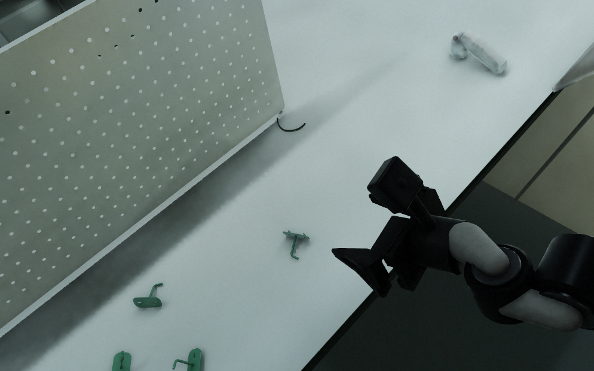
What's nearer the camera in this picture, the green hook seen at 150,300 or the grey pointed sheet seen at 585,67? green hook
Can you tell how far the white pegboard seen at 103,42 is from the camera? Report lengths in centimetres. 58.0
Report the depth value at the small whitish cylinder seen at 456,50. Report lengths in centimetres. 92.5
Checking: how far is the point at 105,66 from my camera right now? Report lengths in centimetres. 59.9
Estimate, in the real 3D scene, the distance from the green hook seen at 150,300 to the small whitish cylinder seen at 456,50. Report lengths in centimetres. 75.7
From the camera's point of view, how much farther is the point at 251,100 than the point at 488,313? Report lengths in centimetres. 42.3
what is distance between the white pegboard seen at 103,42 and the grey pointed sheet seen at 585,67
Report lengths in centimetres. 83.1
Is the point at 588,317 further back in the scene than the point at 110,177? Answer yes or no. no
